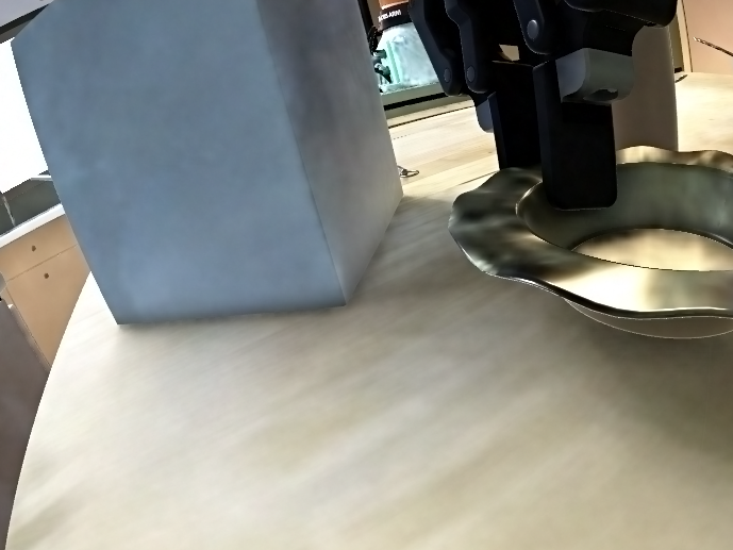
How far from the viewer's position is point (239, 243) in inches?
5.15

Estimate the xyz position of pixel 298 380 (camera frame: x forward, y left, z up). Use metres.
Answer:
(0.105, 0.017, -0.026)

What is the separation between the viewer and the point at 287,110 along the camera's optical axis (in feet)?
0.355

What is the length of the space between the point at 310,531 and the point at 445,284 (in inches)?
3.33

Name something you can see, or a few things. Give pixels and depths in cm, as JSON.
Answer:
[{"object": "small metal dish", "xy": [718, 261], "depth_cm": 8.0}, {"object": "light blue tissue box", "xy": [176, 205], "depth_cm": 13.0}]

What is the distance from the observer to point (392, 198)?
0.202m

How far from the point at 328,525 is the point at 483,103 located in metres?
0.125

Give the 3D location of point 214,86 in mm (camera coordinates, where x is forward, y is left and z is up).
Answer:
(108, 42, 52)

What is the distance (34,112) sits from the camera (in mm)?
126

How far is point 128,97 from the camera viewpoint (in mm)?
115

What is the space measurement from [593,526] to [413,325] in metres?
0.071

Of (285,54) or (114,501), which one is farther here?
(285,54)

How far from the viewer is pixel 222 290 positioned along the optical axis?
142 millimetres

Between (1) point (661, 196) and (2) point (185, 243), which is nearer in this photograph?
(1) point (661, 196)

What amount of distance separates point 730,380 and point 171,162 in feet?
0.512

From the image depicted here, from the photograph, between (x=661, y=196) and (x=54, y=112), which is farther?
(x=54, y=112)

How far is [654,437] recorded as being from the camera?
62 millimetres

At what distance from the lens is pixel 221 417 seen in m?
0.098
